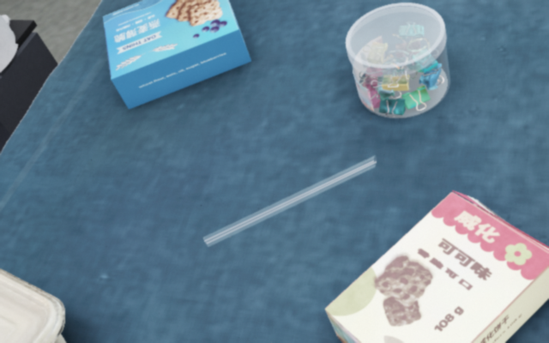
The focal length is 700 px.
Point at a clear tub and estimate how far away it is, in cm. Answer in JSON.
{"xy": [414, 93], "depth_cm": 68.6}
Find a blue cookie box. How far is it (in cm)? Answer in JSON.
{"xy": [167, 51], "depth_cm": 81.2}
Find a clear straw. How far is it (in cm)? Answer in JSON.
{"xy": [300, 195], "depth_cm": 67.2}
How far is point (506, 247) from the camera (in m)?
0.53
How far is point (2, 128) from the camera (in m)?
0.99
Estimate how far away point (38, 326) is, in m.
0.59
